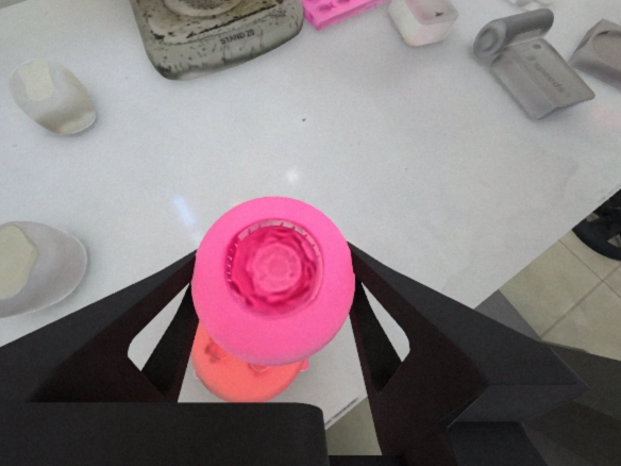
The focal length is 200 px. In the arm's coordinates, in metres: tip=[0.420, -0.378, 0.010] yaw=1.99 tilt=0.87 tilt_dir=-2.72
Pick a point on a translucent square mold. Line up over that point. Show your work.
Translucent square mold: at (412, 2)
Going straight down, the gripper lands at: (277, 262)
Offset right in the picture ~ 0.159 m
Offset up in the picture ~ 0.300 m
Picture right, in the arm's axes = (cos(yaw), sin(yaw)) = (cos(1.99), sin(1.99)) = (-0.407, 0.913)
Picture up, in the arm's axes = (-sin(yaw), cos(yaw)) = (-0.913, -0.407)
Move = offset right * picture right + offset up * picture up = 0.159 * (-0.407, 0.913) + 0.300 * (-0.913, -0.407) = (-0.339, 0.023) m
Goal = tip + move = (0.420, -0.378) + (-0.339, 0.023) = (0.081, -0.355) m
Distance to move = sqrt((-0.339)**2 + 0.023**2) = 0.340 m
Already lined up (within 0.02 m)? 0.340 >= 0.02, so no
